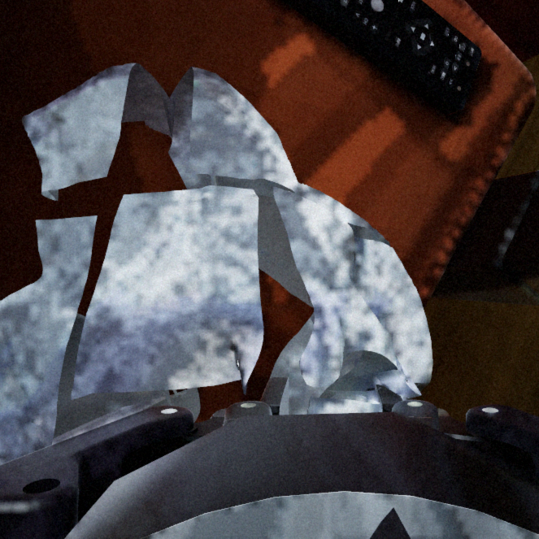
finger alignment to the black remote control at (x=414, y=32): Right 52 millimeters, then up 193 millimeters.
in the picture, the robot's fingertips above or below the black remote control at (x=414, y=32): Below.
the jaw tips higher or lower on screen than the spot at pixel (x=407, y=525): Higher.
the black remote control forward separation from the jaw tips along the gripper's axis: 172 millimeters.
